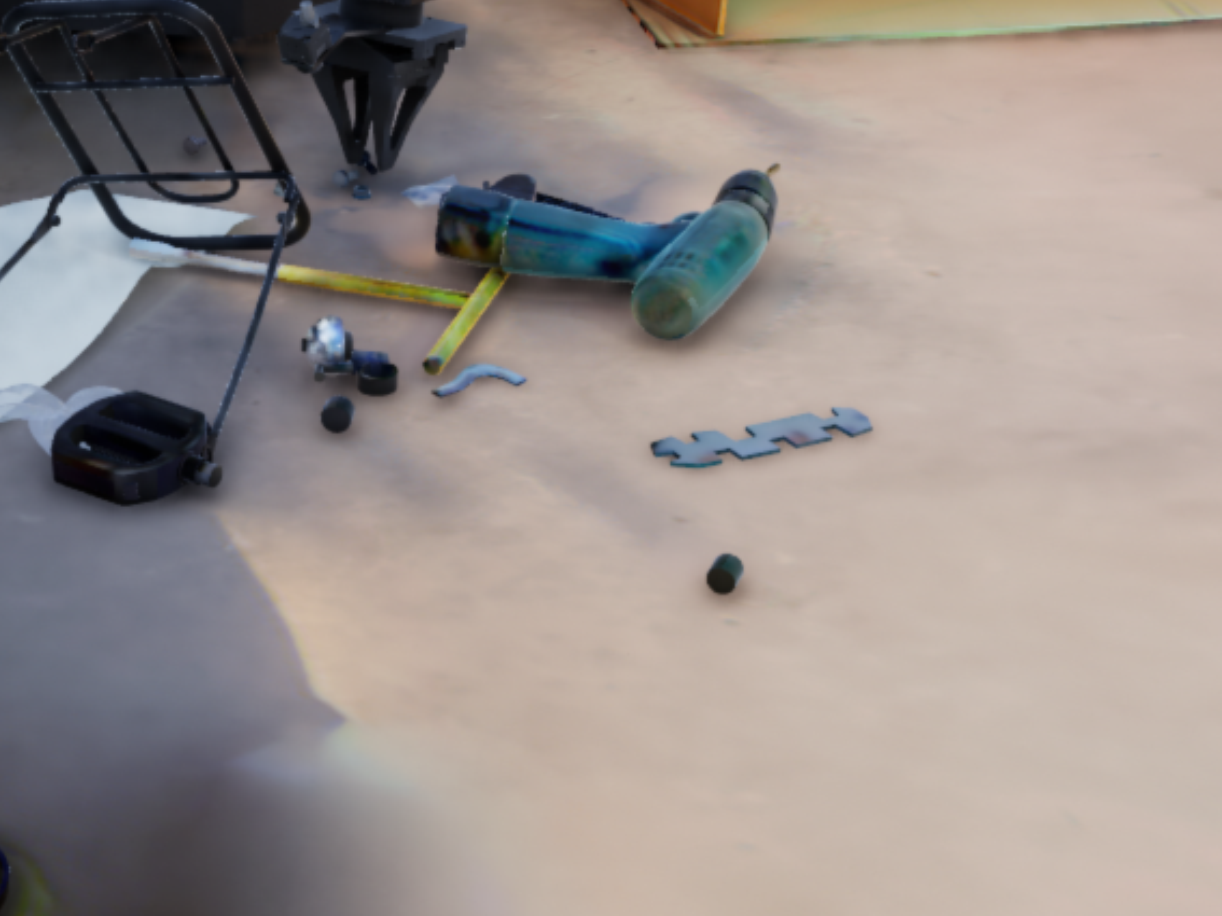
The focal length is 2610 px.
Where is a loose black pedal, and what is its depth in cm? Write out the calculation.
Location: (139, 429)
Edges: (51, 466), (210, 429)
Span in the image = √((210 - 51)² + (466 - 429)²) = 163 px
Actual span ≈ 8.6 cm
Distance = focal length · actual span / span in the image = 2610 · 8.6 / 163 = 137.7 cm
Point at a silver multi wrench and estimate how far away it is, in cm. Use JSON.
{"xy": [720, 445], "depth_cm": 144.0}
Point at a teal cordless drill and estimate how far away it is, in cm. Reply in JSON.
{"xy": [490, 231], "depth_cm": 160.5}
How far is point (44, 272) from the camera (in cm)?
158.7
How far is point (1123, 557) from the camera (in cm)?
135.1
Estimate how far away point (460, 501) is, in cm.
138.2
